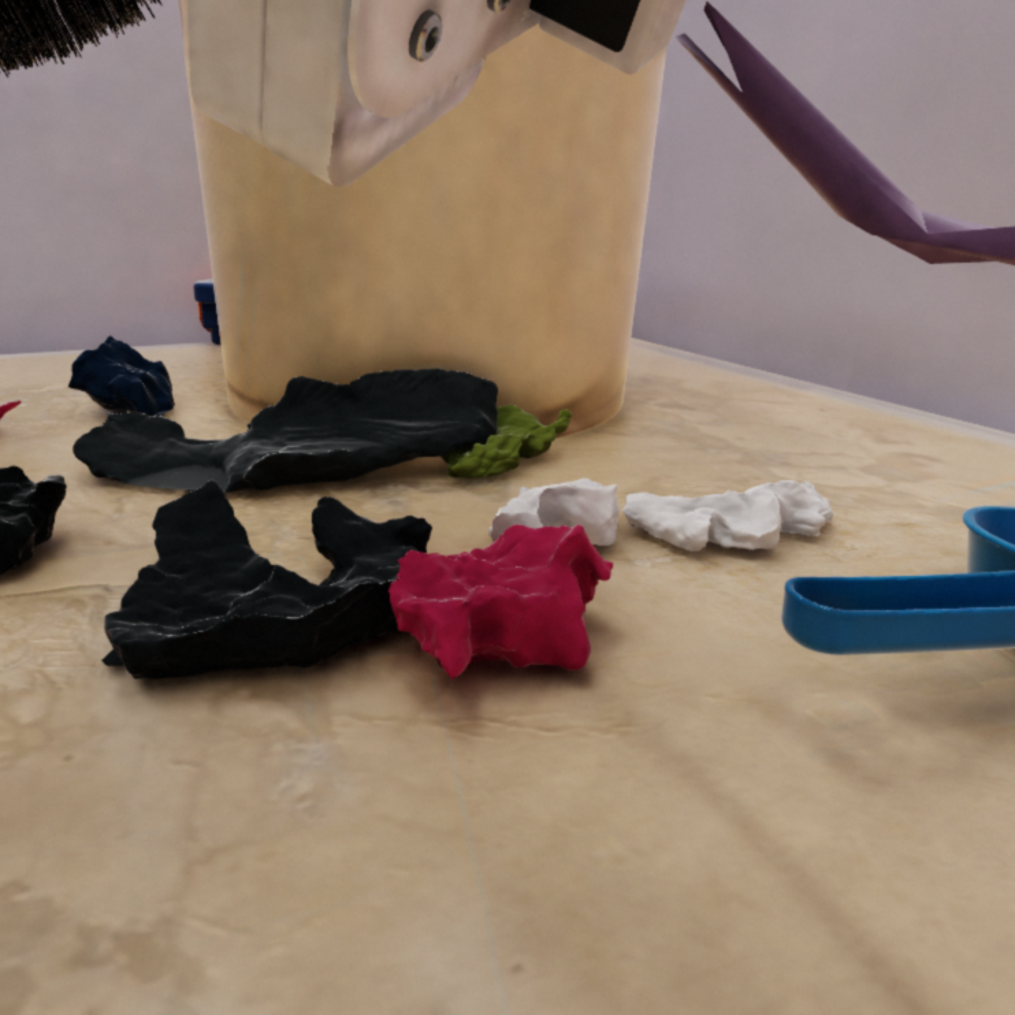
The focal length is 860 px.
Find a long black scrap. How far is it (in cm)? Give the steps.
Pixel: (155, 456)
Edges: (75, 455), (496, 409)
Apparent span = sqrt((496 - 75)**2 + (455 - 409)**2) = 424 px
True span ~ 16.1 cm
Depth = focal length * true span / apparent span = 860 * 16.1 / 424 = 32.7 cm
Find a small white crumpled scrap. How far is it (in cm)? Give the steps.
Pixel: (691, 521)
Edges: (634, 526), (831, 509)
Apparent span = sqrt((831 - 634)**2 + (526 - 509)**2) = 198 px
True span ~ 6.5 cm
Depth = focal length * true span / apparent span = 860 * 6.5 / 198 = 28.2 cm
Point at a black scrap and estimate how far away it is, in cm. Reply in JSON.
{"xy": [171, 613], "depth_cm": 20.5}
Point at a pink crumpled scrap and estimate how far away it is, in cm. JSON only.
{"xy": [479, 606], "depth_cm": 18.8}
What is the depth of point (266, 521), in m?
0.287
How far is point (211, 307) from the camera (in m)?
0.590
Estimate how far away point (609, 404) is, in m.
0.409
